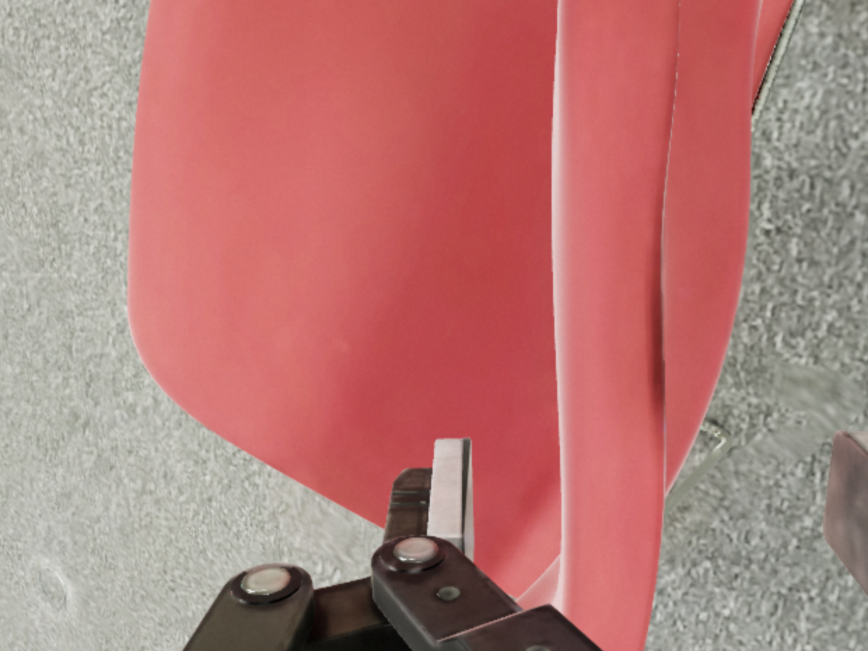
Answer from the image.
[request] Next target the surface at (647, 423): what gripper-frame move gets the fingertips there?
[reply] Right 0.3 centimetres, up 0.4 centimetres, forward 1.3 centimetres
